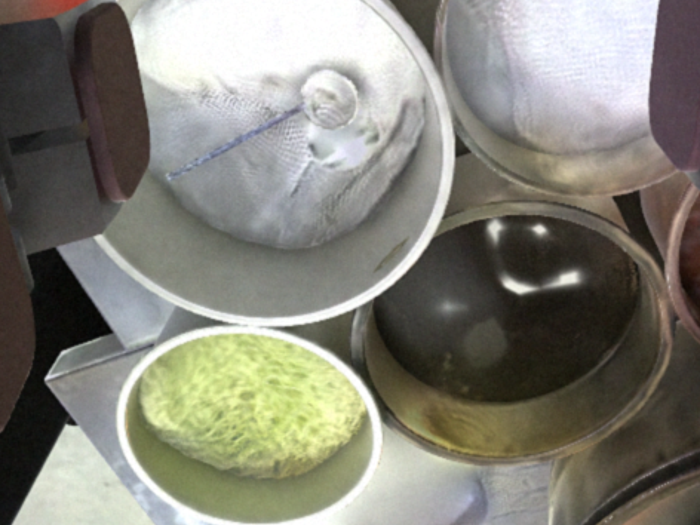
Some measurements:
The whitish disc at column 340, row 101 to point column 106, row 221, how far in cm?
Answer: 32.2 cm
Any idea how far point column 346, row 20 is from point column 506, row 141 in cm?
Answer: 10.8 cm
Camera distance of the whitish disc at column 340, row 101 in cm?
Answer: 43.1 cm
